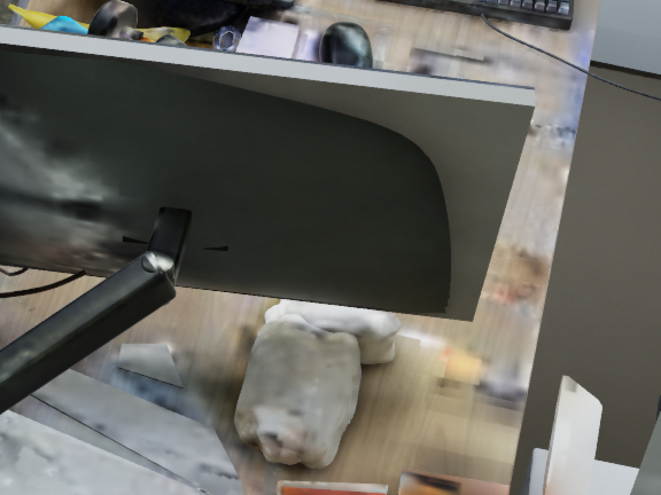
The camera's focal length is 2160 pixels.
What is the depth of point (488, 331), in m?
2.51
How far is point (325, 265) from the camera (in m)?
2.29
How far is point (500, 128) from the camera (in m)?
2.12
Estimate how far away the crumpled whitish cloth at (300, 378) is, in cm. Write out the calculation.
Actual span ≈ 12.7 cm
Edge pixels: (248, 364), (358, 394)
Span in pixels = √((358 − 248)² + (394 − 364)²) = 114 px
Depth = focal length × actual span ÷ span in pixels = 2160 × 12.7 ÷ 114 = 240.6 cm
